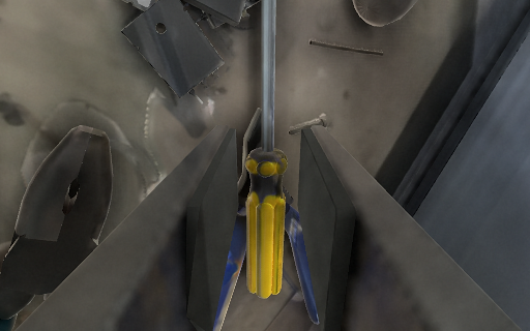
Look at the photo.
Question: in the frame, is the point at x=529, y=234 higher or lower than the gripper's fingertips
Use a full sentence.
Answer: In the frame, the point at x=529, y=234 appears lower than the gripper's fingertips.

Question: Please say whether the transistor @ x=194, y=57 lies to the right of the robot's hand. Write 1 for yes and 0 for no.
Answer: 0

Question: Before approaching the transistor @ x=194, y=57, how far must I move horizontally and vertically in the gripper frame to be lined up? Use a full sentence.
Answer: To center the transistor @ x=194, y=57 on the tool axis, the gripper moves 2.5 cm left and 3.5 cm up.

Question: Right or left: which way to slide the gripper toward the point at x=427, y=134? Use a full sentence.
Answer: From the hand's current position, the point at x=427, y=134 is to the right.

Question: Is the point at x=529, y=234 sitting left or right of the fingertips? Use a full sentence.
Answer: From the hand's current position, the point at x=529, y=234 is to the right.

